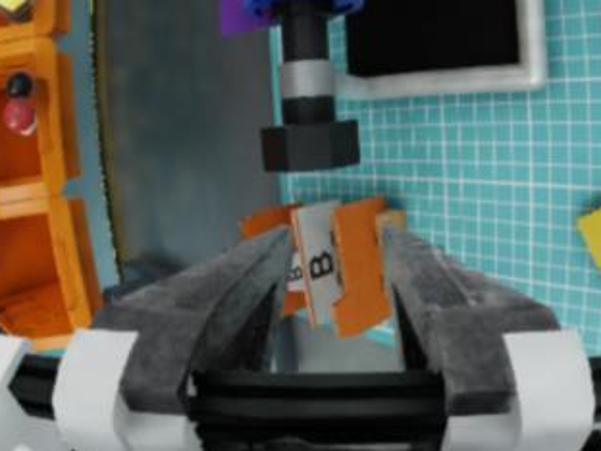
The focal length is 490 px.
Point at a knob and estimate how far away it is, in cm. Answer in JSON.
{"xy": [311, 124], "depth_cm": 17.3}
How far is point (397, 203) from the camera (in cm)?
28.6
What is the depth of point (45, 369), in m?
0.080
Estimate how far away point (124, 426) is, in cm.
6.8
